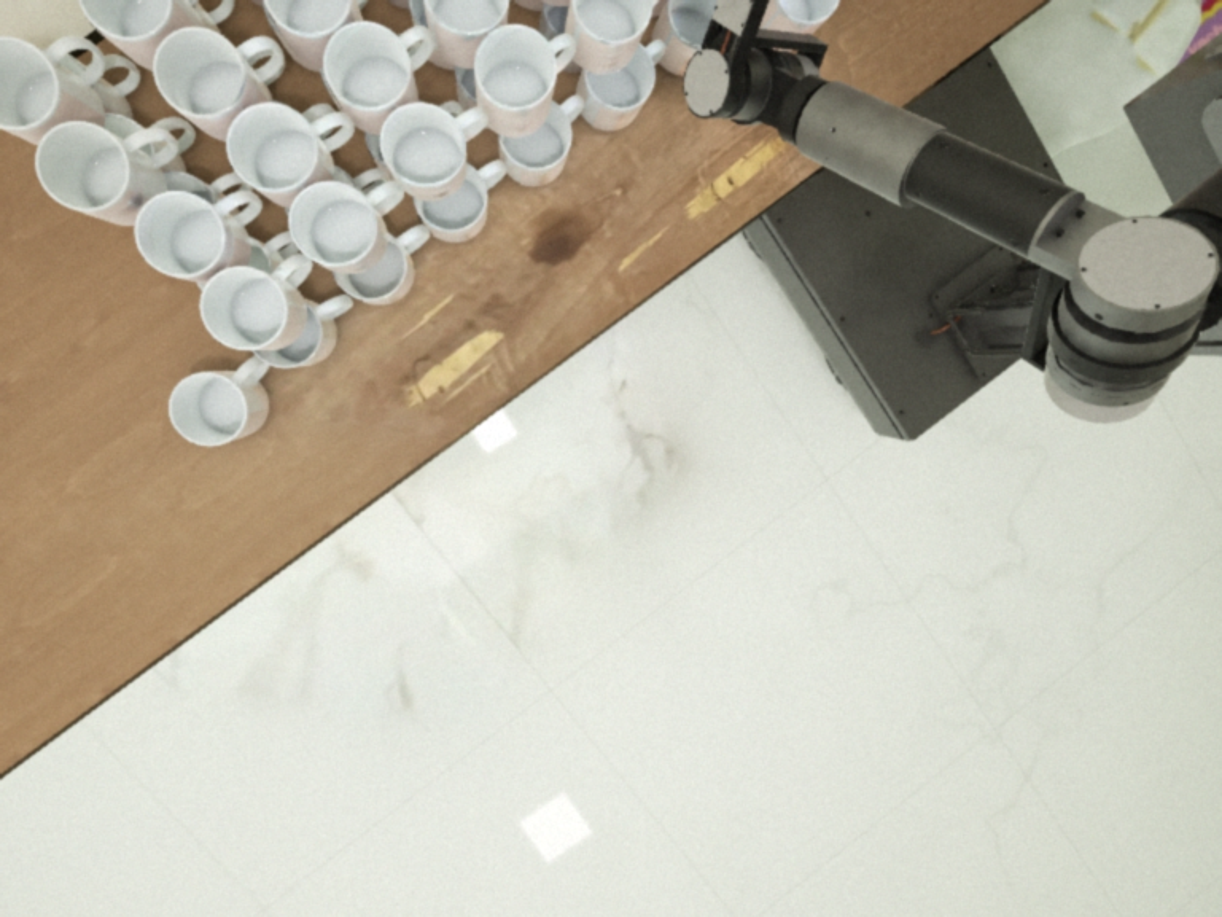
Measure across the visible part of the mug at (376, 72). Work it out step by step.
True size ~ 11.2 cm
Opposite edges: (371, 133), (380, 25)
Size in the image = sqrt((380 - 371)**2 + (133 - 25)**2) = 108 px
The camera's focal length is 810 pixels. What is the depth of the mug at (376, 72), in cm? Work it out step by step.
Distance from the camera = focal length * true size / size in the image = 810 * 11.2 / 108 = 84.0 cm
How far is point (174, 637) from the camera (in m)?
1.024
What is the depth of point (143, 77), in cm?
93.8
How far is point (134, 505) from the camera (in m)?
0.996
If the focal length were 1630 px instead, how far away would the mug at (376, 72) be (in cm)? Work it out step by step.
Distance from the camera = focal length * true size / size in the image = 1630 * 11.2 / 108 = 169.0 cm
